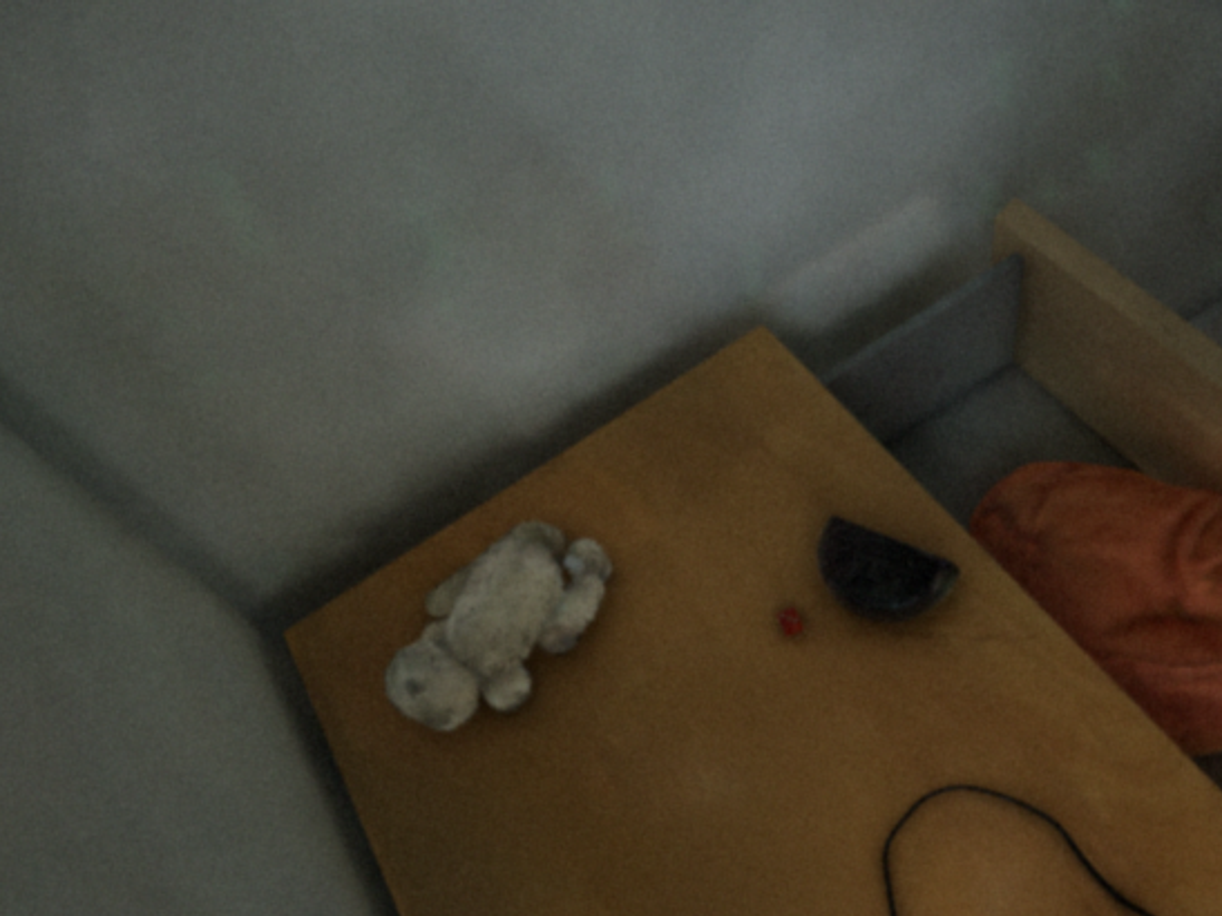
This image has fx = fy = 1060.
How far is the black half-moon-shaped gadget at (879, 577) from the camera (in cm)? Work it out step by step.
Actual size ~ 9.0 cm
Edges: (818, 553), (940, 602)
Size in the image = sqrt((940 - 818)**2 + (602 - 553)**2) = 131 px
Depth = focal length * actual size / size in the image = 1060 * 9.0 / 131 = 72.8 cm
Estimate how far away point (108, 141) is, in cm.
61.6
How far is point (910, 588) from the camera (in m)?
0.735
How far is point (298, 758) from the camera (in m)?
0.839
